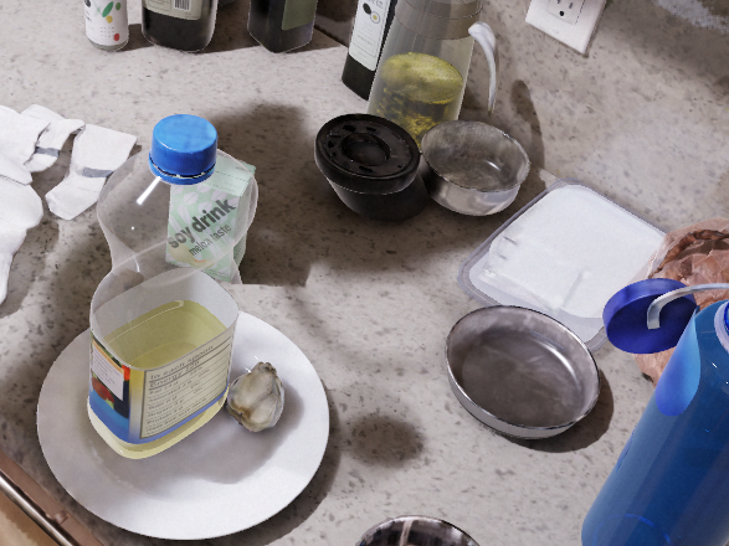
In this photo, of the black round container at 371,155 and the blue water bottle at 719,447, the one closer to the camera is the blue water bottle.
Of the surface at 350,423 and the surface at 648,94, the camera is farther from the surface at 648,94.
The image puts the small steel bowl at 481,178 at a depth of 115.3 cm.
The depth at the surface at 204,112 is 115.0 cm.
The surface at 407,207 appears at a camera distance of 107.6 cm.
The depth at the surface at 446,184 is 108.3 cm.
